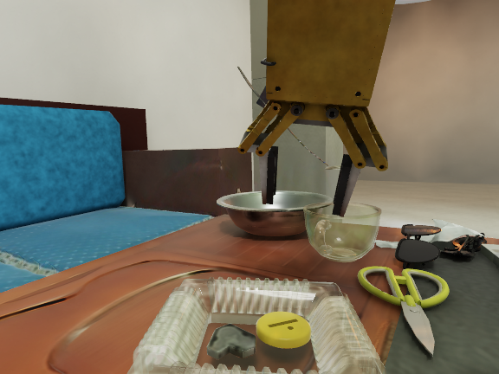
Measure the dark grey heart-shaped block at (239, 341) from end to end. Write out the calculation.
True size ~ 3.8 cm
Edge pixels: (209, 341), (256, 341)
Size in pixels = 256 - 209 = 47 px
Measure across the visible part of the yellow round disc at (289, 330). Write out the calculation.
True size ~ 4.6 cm
Edge pixels: (256, 330), (311, 330)
Size in pixels = 311 - 256 = 55 px
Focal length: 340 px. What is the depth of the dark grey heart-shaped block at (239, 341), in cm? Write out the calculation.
Depth = focal length * true size / size in pixels = 340 * 3.8 / 47 = 27.5 cm
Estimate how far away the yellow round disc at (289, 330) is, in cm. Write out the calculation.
Depth = focal length * true size / size in pixels = 340 * 4.6 / 55 = 28.4 cm
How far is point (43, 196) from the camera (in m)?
1.45
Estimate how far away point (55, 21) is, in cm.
180.5
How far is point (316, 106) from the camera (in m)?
0.29
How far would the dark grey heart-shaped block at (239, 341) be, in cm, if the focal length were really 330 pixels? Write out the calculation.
Depth = focal length * true size / size in pixels = 330 * 3.8 / 47 = 26.7 cm
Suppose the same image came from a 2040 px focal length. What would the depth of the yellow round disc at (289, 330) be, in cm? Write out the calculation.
Depth = focal length * true size / size in pixels = 2040 * 4.6 / 55 = 170.6 cm
